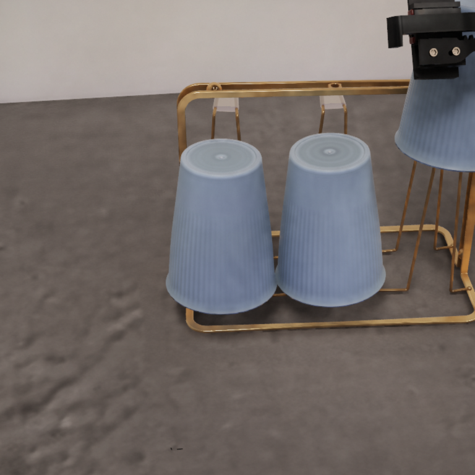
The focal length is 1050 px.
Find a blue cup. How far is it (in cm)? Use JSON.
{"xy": [325, 244], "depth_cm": 75.4}
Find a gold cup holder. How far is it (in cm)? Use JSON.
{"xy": [462, 259], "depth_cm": 86.1}
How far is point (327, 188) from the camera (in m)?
0.735
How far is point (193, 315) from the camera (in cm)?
82.9
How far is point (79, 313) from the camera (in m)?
0.838
